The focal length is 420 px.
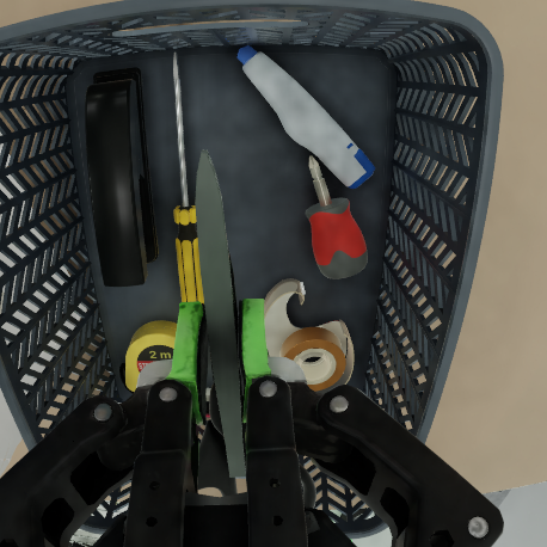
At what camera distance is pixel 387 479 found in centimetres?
9.2

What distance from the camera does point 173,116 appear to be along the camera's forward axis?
0.246 meters

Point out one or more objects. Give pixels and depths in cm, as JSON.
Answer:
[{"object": "black stapler", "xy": [123, 222], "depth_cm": 22.4}, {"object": "correction tape", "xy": [294, 106], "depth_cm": 23.1}, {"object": "long screwdriver", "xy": [192, 270], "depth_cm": 27.2}, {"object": "stubby screwdriver", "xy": [325, 217], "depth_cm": 24.7}]

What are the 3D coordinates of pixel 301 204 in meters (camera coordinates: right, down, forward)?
(0.019, -0.045, 0.275)

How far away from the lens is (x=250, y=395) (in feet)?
0.349

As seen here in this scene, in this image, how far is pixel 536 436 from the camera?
400 mm

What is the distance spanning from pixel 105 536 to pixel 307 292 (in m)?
0.239

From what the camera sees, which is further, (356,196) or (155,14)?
(356,196)

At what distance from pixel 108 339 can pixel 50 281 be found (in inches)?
3.75

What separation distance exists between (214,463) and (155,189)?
174 mm

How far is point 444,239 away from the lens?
0.186 meters

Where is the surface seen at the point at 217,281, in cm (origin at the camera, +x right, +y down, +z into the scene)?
(-1.8, 0.2, 13.4)

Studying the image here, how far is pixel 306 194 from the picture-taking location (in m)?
0.272

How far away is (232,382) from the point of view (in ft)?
0.499

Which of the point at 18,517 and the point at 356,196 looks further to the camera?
the point at 356,196

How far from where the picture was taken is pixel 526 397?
14.53 inches

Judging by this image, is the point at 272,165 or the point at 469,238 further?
the point at 272,165

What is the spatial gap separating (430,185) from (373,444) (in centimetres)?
14.8
